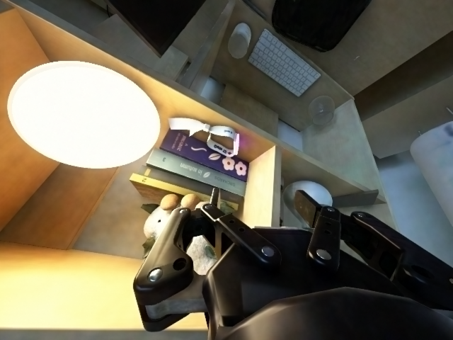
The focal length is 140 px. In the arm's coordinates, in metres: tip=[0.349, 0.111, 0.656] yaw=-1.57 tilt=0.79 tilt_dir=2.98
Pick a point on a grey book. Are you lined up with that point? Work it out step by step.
Grey book: at (158, 159)
Going straight down, the gripper lands at: (273, 18)
Gap right in the image ~ -0.173 m
Gap up in the image ~ -0.055 m
Image right, in the arm's axes = (cos(yaw), sin(yaw)) = (cos(-1.57), sin(-1.57)) = (0.001, -1.000)
Image up, in the arm's axes = (-sin(yaw), cos(yaw)) = (1.000, 0.001)
Move = gap right * image right + gap up * image up = -0.173 * (0.001, -1.000) + (-0.055) * (1.000, 0.001) = (-0.055, 0.173) m
Target = tip + move = (0.349, 0.111) + (-0.055, 0.173) = (0.294, 0.284) m
Distance to move = sqrt((-0.055)**2 + 0.173**2) = 0.182 m
Lined up (within 0.02 m)? 0.182 >= 0.02, so no
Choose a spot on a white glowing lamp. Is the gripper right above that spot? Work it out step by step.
White glowing lamp: at (62, 95)
Going straight down, the gripper lands at: (273, 18)
Gap right in the image ~ -0.225 m
Gap up in the image ~ 0.067 m (as if seen from straight overhead; perspective puts the point's pixel below the landing spot)
Image right, in the arm's axes = (cos(yaw), sin(yaw)) = (cos(-1.57), sin(-1.57)) = (0.001, -1.000)
Image up, in the arm's axes = (-sin(yaw), cos(yaw)) = (1.000, 0.001)
Move = gap right * image right + gap up * image up = -0.225 * (0.001, -1.000) + 0.067 * (1.000, 0.001) = (0.067, 0.225) m
Target = tip + move = (0.349, 0.111) + (0.067, 0.225) = (0.416, 0.336) m
Distance to move = sqrt(0.067**2 + 0.225**2) = 0.235 m
Lined up (within 0.02 m)? 0.235 >= 0.02, so no
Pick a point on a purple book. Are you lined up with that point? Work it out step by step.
Purple book: at (182, 144)
Going straight down, the gripper lands at: (273, 18)
Gap right in the image ~ -0.145 m
Gap up in the image ~ -0.059 m
Image right, in the arm's axes = (cos(yaw), sin(yaw)) = (cos(-1.57), sin(-1.57)) = (0.001, -1.000)
Image up, in the arm's axes = (-sin(yaw), cos(yaw)) = (1.000, 0.001)
Move = gap right * image right + gap up * image up = -0.145 * (0.001, -1.000) + (-0.059) * (1.000, 0.001) = (-0.059, 0.145) m
Target = tip + move = (0.349, 0.111) + (-0.059, 0.145) = (0.290, 0.256) m
Distance to move = sqrt((-0.059)**2 + 0.145**2) = 0.157 m
Lined up (within 0.02 m)? 0.157 >= 0.02, so no
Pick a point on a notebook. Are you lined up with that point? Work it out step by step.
Notebook: at (350, 200)
Going straight down, the gripper lands at: (273, 18)
Gap right in the image ~ 0.307 m
Gap up in the image ~ -0.241 m
Image right, in the arm's axes = (cos(yaw), sin(yaw)) = (cos(-1.57), sin(-1.57)) = (0.001, -1.000)
Image up, in the arm's axes = (-sin(yaw), cos(yaw)) = (1.000, 0.001)
Move = gap right * image right + gap up * image up = 0.307 * (0.001, -1.000) + (-0.241) * (1.000, 0.001) = (-0.241, -0.307) m
Target = tip + move = (0.349, 0.111) + (-0.241, -0.307) = (0.108, -0.196) m
Distance to move = sqrt((-0.241)**2 + (-0.307)**2) = 0.390 m
Lined up (within 0.02 m)? 0.390 >= 0.02, so no
